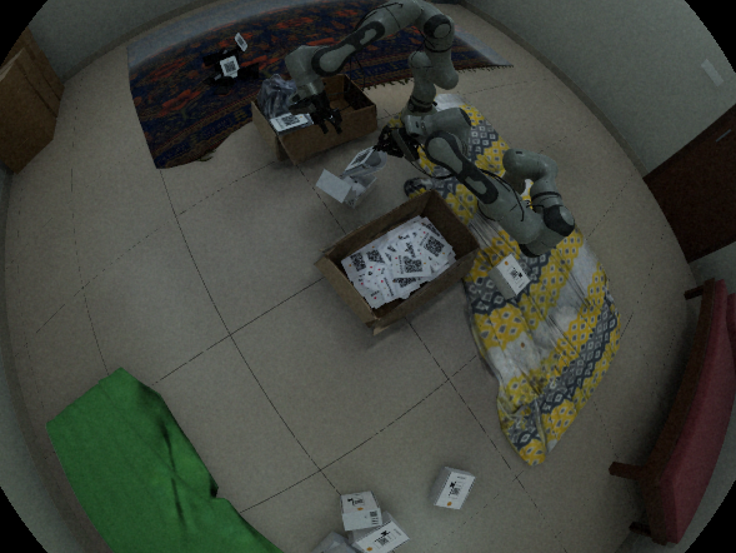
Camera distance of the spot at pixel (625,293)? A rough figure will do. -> 132 cm
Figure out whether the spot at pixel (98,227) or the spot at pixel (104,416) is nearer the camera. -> The spot at pixel (104,416)
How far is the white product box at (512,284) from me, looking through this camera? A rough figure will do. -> 110 cm
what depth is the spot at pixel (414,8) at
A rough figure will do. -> 63 cm
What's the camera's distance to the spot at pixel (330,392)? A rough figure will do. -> 96 cm
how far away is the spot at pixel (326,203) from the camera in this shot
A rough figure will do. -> 117 cm
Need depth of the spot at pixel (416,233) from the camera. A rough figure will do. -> 114 cm
